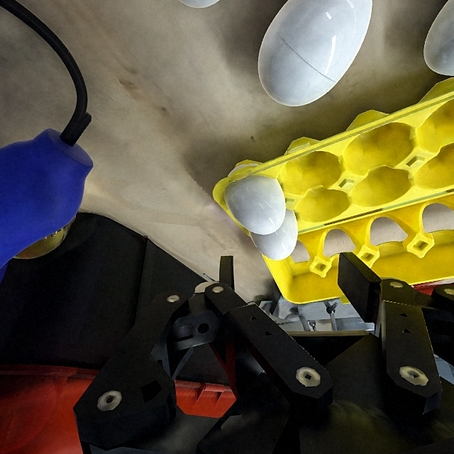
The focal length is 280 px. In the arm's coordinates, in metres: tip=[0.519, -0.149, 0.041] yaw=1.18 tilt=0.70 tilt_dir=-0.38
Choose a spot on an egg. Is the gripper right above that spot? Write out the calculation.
Egg: at (241, 195)
Spot straight below the gripper: (272, 177)
Error right in the picture ≈ -0.024 m
Error up in the picture ≈ -0.005 m
Picture right, in the arm's axes = (cos(yaw), sin(yaw)) = (cos(1.18), sin(1.18)) = (0.381, 0.925)
Picture up, in the arm's axes = (-sin(yaw), cos(yaw)) = (-0.925, 0.381)
Move = error right * picture right + error up * picture up = -0.024 * (0.381, 0.925) + (-0.005) * (-0.925, 0.381) = (-0.005, -0.024) m
Target = tip + move = (0.519, -0.149) + (-0.005, -0.024) = (0.514, -0.173) m
Length of the move = sqrt((-0.005)^2 + (-0.024)^2) = 0.025 m
Lined up (within 0.02 m)? 0.025 >= 0.02, so no
